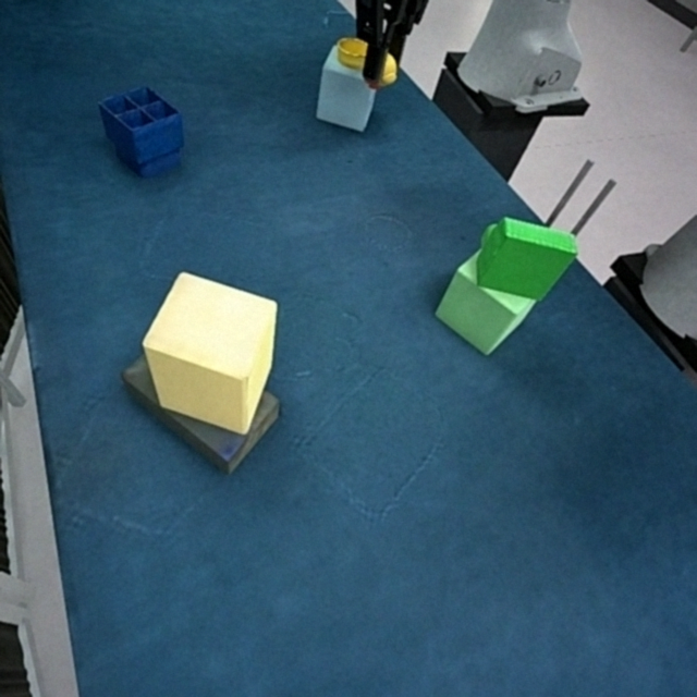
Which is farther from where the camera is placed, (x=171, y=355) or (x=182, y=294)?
(x=182, y=294)

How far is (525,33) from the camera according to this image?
70.5 centimetres

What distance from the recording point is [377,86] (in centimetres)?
53.0

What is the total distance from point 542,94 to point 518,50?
103 millimetres

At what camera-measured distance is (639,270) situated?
1.903ft

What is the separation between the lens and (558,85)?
0.796 meters

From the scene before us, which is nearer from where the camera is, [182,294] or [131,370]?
[182,294]

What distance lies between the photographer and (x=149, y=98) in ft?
1.774

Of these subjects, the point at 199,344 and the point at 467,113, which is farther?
the point at 467,113

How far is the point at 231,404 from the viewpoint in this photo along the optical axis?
32.2cm

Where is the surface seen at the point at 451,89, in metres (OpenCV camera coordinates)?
(0.179, -0.450, 0.825)

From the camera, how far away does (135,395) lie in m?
0.380

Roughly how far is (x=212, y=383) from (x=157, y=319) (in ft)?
0.177

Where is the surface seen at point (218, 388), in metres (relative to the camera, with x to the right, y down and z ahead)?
(-0.085, 0.026, 0.309)

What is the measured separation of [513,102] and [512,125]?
0.055m

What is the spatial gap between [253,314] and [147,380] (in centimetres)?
11.5

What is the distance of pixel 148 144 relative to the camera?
50.9cm
